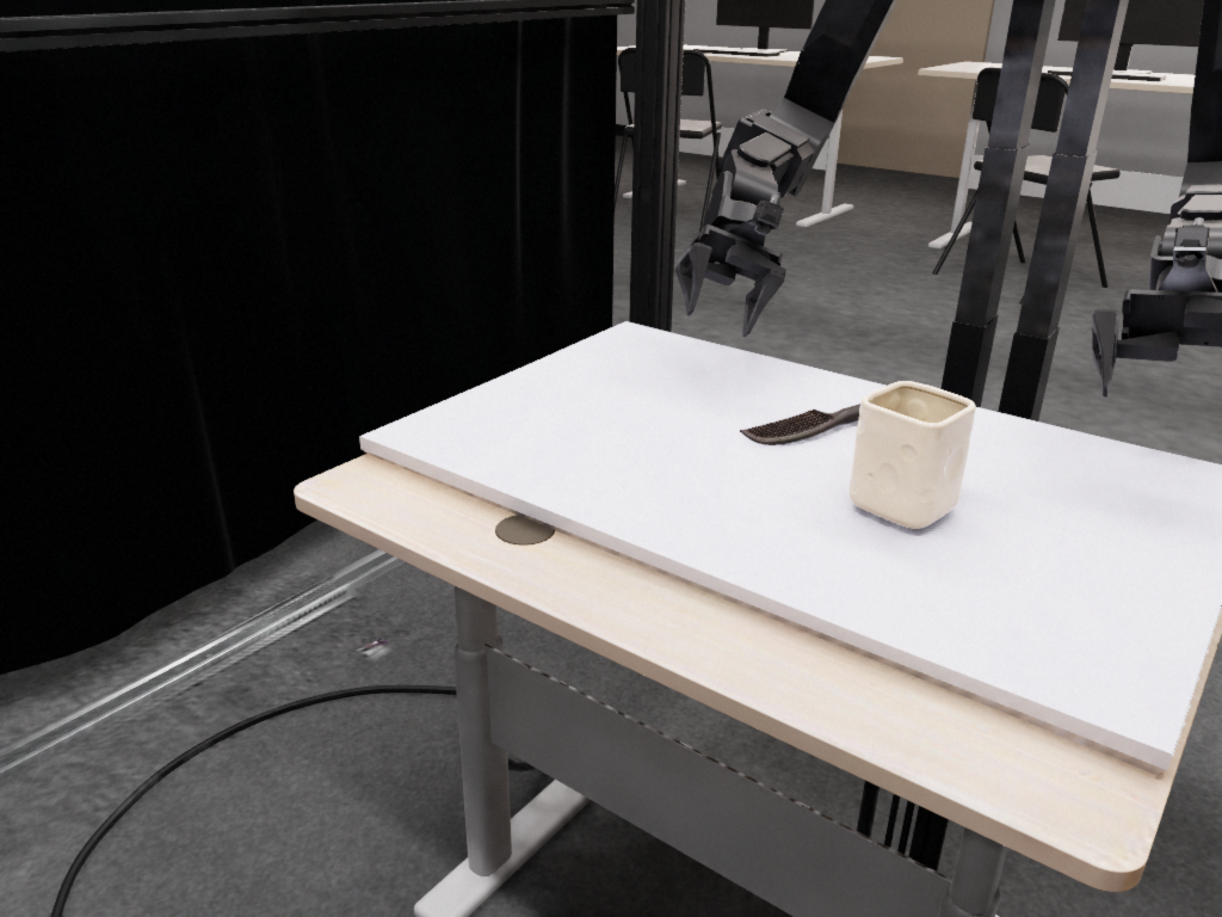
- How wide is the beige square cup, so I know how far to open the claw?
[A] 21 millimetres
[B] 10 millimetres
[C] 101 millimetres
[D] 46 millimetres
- [C]
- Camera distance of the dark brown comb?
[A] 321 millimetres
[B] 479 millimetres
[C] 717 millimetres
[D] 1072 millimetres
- [D]
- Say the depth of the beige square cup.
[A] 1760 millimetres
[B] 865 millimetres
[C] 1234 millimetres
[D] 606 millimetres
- [B]
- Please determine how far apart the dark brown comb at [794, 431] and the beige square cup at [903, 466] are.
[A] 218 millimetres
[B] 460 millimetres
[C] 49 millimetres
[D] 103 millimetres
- [A]
